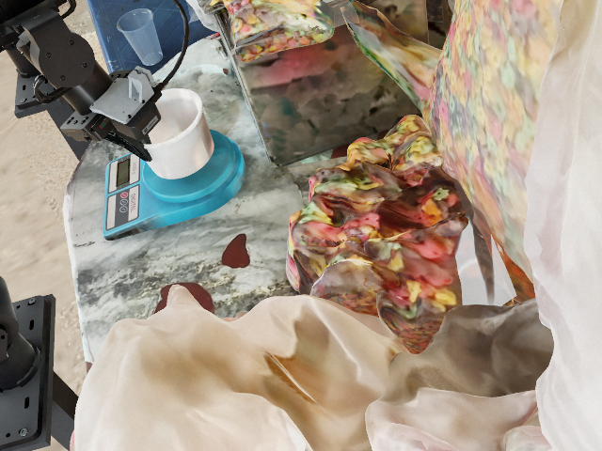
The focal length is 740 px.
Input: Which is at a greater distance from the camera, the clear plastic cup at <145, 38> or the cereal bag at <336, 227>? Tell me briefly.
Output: Farther: the clear plastic cup
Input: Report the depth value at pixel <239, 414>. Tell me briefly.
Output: Looks like 52.3 cm.
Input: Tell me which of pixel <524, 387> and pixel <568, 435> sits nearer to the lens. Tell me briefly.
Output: Pixel <568, 435>, by the look of it.
